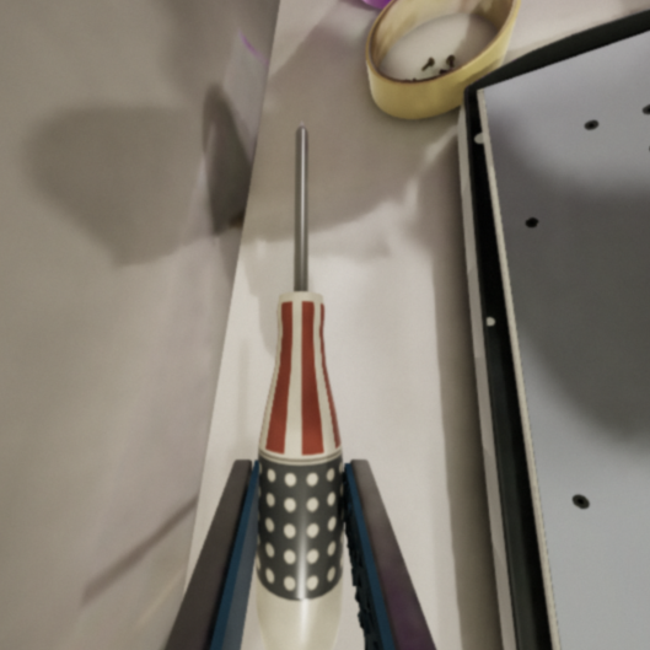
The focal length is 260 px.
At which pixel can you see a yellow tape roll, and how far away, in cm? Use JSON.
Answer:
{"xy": [430, 1], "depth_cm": 17.2}

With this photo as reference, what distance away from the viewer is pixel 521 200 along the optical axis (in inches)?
5.16

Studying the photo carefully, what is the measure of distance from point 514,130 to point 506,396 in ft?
0.432

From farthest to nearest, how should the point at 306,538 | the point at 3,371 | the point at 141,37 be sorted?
the point at 141,37 → the point at 3,371 → the point at 306,538

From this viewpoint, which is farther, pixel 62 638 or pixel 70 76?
pixel 62 638

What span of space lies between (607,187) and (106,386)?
0.894 ft

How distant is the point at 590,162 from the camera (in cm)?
12.5

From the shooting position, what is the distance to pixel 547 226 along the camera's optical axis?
5.00 inches

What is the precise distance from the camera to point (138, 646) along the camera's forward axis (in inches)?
7.35

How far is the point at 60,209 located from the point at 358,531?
18.4cm

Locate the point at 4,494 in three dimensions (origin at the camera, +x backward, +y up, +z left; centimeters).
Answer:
(-10.9, -7.6, 14.8)

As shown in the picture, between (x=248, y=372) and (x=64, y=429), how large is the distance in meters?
0.105

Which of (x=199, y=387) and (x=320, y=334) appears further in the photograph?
(x=199, y=387)

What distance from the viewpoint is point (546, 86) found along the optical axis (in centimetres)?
13.3

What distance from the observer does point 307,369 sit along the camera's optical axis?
3.43 inches

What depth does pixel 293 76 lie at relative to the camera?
0.704 ft

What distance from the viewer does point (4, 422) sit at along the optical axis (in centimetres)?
10.5

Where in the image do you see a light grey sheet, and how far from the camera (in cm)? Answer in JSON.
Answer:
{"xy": [554, 648], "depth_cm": 11.5}

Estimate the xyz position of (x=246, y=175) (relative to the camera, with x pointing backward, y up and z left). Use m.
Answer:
(-0.248, 0.155, 0.084)
